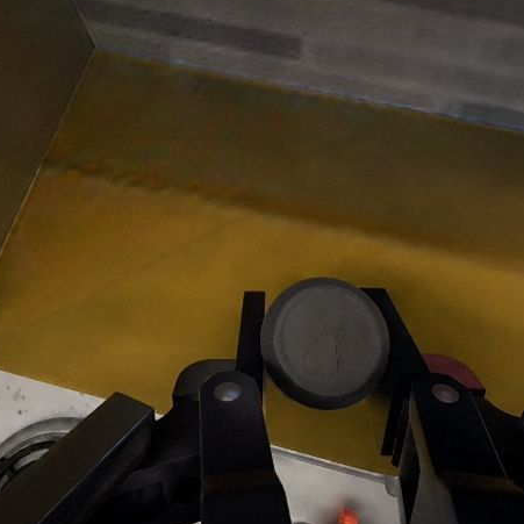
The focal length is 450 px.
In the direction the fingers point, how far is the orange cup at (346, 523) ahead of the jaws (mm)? 147 millimeters
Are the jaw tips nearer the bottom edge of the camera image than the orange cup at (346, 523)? no
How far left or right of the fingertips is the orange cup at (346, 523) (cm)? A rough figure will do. right by 6 centimeters
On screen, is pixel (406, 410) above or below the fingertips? below
